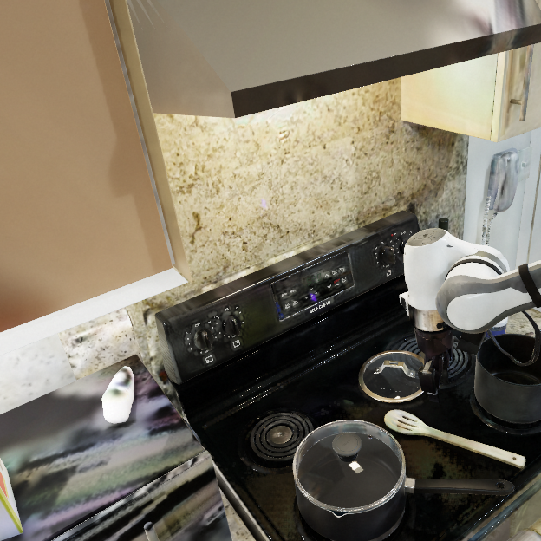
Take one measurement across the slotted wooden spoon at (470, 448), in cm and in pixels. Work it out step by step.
Physical size: about 29.8 cm
Edges: (384, 415), (522, 468)
Size in pixels = sqrt((522 - 384)^2 + (468 - 415)^2) = 148 px
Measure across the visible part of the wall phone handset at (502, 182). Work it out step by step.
Physical size: about 20.0 cm
Edges: (499, 212), (506, 149)
Size in pixels = sqrt((506 - 499)^2 + (212 - 149)^2) = 63 px
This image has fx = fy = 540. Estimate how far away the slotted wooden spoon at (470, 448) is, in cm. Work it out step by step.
Distance from the camera = focal length * physical size / size in pixels = 540 * 29.8 / 148 = 108.7 cm
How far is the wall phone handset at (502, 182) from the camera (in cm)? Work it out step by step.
Distance from the camera = focal length * physical size / size in pixels = 540 * 20.0 / 63 = 171.4 cm
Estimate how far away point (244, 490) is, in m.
1.074
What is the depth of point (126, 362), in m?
1.098
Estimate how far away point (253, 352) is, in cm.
131.5
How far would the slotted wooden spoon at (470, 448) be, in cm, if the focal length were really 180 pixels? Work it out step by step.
Distance from the camera = focal length * physical size / size in pixels = 180 * 29.8 / 148 = 36.2 cm
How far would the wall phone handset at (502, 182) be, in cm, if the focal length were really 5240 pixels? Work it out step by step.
Distance from the camera = focal length * physical size / size in pixels = 5240 * 20.0 / 63 = 1663.5 cm
